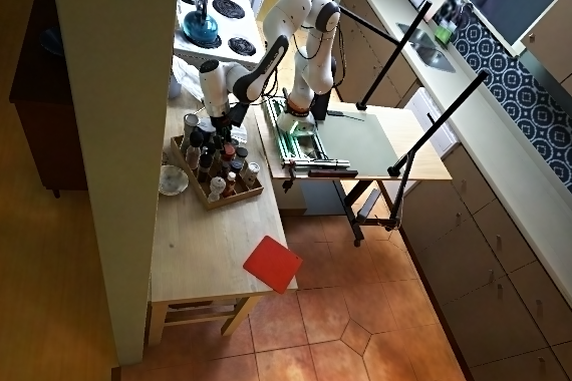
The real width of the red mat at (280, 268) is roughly 0.18 m.
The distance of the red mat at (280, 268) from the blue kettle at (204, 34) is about 1.40 m.
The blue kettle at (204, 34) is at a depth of 1.90 m.
